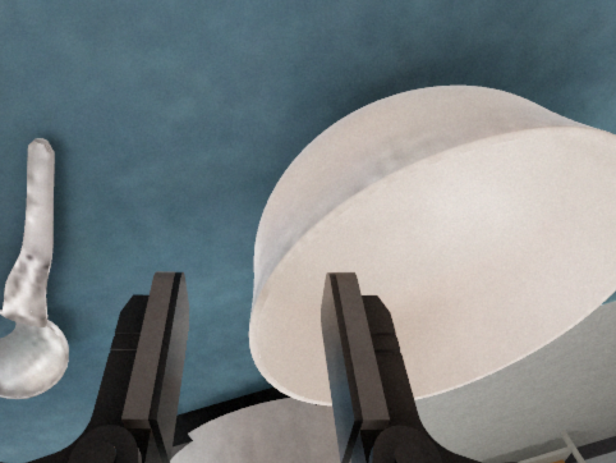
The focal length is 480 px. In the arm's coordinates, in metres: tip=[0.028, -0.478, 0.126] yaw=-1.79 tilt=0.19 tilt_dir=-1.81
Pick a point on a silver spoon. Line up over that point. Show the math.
Silver spoon: at (42, 357)
Going straight down, the gripper lands at: (219, 155)
Error right in the image ≈ -0.086 m
Error up in the image ≈ -0.097 m
Image right, in the arm's axes = (cos(yaw), sin(yaw)) = (cos(-1.79), sin(-1.79)) = (-0.217, -0.976)
Image up, in the arm's axes = (-sin(yaw), cos(yaw)) = (0.976, -0.217)
Move = error right × image right + error up × image up = -0.086 × (-0.217, -0.976) + (-0.097) × (0.976, -0.217) = (-0.076, 0.105) m
Goal = tip + move = (0.028, -0.478) + (-0.076, 0.105) = (-0.048, -0.373) m
Length of the move = √((-0.076)² + 0.105²) = 0.130 m
Lined up before the move (within 0.02 m)? 0.130 ≥ 0.02, so no
